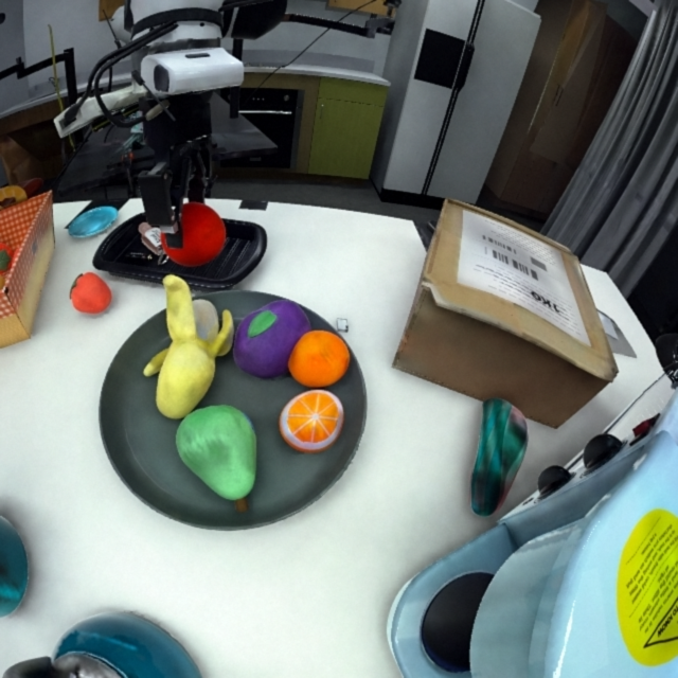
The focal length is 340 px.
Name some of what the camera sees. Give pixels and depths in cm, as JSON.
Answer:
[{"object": "yellow plush banana", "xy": [192, 357], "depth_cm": 28.0}, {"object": "green plush pear", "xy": [221, 458], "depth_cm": 22.3}, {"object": "large red plush toy", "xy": [196, 243], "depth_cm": 34.1}, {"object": "brown cardboard box", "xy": [483, 271], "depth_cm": 31.5}, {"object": "elongated teal-green toy", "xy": [499, 448], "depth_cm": 26.6}]

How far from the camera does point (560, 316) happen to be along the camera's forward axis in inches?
11.77

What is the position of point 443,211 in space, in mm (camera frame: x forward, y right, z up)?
(406, 137, 168)

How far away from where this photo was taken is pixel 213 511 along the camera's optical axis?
0.24 m

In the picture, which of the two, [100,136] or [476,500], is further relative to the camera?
[100,136]

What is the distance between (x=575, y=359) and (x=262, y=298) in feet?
1.07

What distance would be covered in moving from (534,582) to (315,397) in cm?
21.6

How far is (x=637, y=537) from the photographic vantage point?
0.07 meters

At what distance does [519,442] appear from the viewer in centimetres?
27.1

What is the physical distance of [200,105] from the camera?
0.25 meters

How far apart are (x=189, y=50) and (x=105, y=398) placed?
316 mm

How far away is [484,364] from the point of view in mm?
320

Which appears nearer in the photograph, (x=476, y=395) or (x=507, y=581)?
(x=507, y=581)

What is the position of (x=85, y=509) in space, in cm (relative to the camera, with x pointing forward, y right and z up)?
(21.4, -22.7, -15.2)

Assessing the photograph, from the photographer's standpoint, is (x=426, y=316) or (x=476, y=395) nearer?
(x=426, y=316)

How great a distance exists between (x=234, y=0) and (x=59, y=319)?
42.2 centimetres

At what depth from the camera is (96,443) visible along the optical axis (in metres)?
0.26

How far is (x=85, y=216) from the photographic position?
480 millimetres
